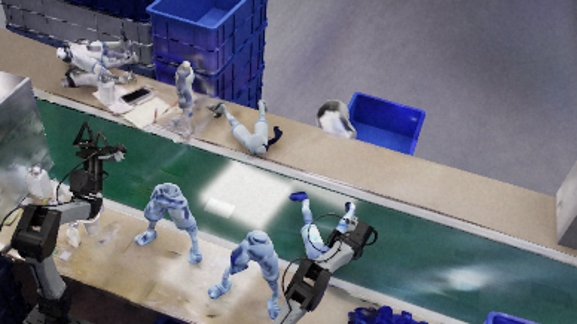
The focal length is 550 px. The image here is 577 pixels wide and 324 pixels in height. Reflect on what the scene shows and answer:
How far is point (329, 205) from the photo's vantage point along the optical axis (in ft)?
7.113

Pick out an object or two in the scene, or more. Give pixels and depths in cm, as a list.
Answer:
- figure legs (155, 208): 178.6 cm
- shiny metal sheet structure (5, 115): 184.3 cm

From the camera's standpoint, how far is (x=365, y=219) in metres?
2.132

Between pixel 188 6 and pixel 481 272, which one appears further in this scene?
pixel 188 6

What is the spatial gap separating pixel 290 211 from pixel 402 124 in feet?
3.447

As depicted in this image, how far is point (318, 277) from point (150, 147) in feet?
3.643

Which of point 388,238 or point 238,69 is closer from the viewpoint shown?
point 388,238

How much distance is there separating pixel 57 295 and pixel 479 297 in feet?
4.510

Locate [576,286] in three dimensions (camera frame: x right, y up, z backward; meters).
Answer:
(1.041, -0.449, -1.978)

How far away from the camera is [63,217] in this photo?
4.942 ft

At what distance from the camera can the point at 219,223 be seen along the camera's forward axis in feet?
6.736

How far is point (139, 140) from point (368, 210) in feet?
3.333

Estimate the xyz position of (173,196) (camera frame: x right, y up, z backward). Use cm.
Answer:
(-36.7, -11.1, -174.2)

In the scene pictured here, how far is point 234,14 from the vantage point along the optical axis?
2558 millimetres

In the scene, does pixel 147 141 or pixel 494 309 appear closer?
pixel 494 309

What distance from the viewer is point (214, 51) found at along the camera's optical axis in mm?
2505

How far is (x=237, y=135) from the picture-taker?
2354 mm

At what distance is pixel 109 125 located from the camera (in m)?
2.412
